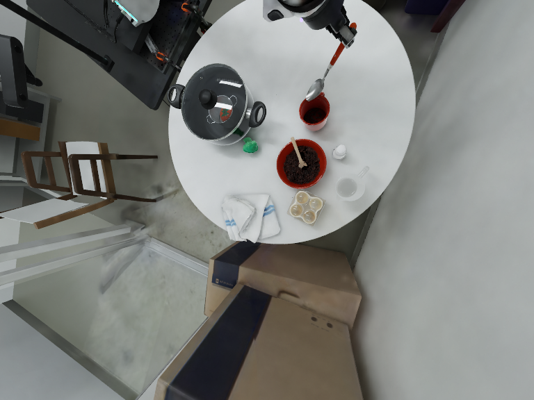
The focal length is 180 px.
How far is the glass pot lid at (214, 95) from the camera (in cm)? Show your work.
Real size ≈ 24.8 cm
Edge pixels: (204, 140), (223, 63)
Size in pixels = √((223 - 204)² + (140 - 63)²) = 79 px
Depth = focal length · real size / size in pixels = 180 · 24.8 / 79 = 56.5 cm
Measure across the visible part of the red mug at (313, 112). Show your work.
Real size ≈ 8.7 cm
Edge pixels: (301, 118), (329, 106)
Size in pixels = √((329 - 301)² + (118 - 106)²) = 30 px
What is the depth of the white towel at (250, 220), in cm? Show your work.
Real size ≈ 18.1 cm
Edge pixels: (244, 194), (256, 240)
Size in pixels = √((256 - 244)² + (240 - 194)²) = 48 px
Depth = focal length · real size / size in pixels = 180 · 18.1 / 48 = 67.9 cm
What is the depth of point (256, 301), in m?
0.85
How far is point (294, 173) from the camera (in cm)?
63.8
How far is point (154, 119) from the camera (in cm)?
174.2
